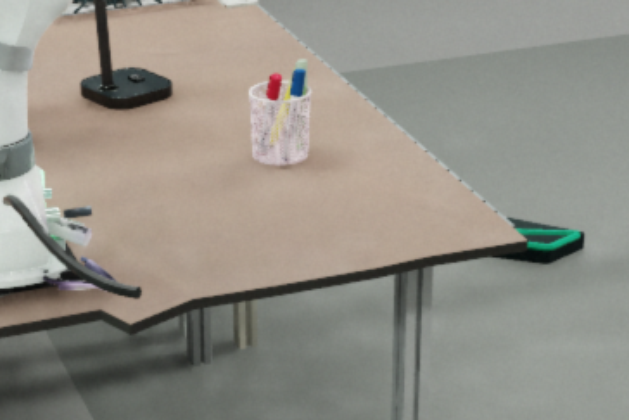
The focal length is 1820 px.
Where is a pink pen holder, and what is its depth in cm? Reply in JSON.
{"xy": [277, 156], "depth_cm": 261.3}
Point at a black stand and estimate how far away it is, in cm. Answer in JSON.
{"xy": [121, 85], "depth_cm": 286.4}
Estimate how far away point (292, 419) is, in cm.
340.2
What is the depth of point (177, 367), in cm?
360.6
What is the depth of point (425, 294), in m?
2.453
